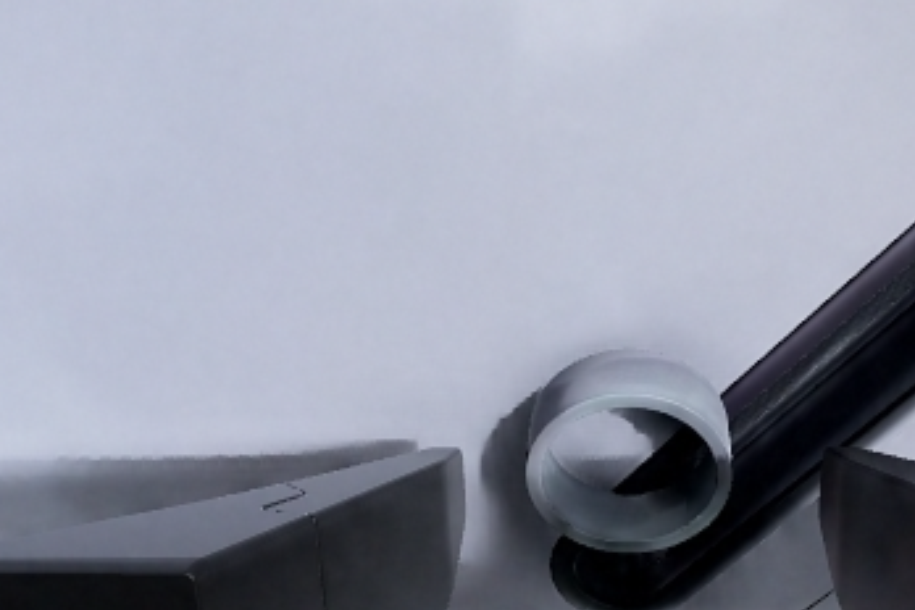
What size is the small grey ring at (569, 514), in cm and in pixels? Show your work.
Real span ~ 2.6 cm
Opposite edges: (525, 450), (730, 450)
Span in pixels = 730 - 525 = 205 px
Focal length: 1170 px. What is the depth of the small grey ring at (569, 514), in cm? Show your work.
Depth = focal length * real span / span in pixels = 1170 * 2.6 / 205 = 14.8 cm
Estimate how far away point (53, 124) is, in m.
0.137
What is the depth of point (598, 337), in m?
0.154
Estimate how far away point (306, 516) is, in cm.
9.6
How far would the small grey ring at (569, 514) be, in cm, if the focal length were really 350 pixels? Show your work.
Depth = focal length * real span / span in pixels = 350 * 2.6 / 205 = 4.4 cm
